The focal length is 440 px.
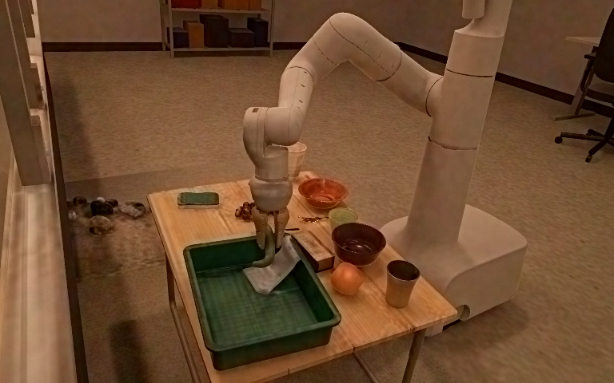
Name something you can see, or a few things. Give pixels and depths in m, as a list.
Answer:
- green cup [334, 219]: 1.308 m
- green tray [273, 321]: 0.963 m
- grey cloth [283, 259]: 1.105 m
- orange-red bowl [333, 195]: 1.480 m
- dark purple bowl [352, 246]: 1.232 m
- green curved vegetable [270, 237]: 1.026 m

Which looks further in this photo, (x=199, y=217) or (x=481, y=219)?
(x=481, y=219)

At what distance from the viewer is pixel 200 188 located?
1.465 m

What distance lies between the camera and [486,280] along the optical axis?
1525 mm

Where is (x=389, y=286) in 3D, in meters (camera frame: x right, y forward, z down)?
(0.191, 1.023, 0.220)

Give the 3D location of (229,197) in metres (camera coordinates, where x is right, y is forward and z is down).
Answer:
(-0.249, 1.431, 0.019)

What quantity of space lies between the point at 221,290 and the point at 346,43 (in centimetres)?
69.0

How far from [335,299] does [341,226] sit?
23.6 centimetres

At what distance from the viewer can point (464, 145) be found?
1315 millimetres

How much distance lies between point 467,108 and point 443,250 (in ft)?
1.570

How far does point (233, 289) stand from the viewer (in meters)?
1.042

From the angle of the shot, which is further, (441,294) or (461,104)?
(441,294)

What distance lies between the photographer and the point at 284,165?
0.947m

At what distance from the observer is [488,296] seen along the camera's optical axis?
1576mm

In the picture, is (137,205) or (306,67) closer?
(306,67)

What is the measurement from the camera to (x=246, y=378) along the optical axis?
32.79 inches

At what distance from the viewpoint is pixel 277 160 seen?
932 mm

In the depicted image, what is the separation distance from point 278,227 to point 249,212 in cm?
34.8
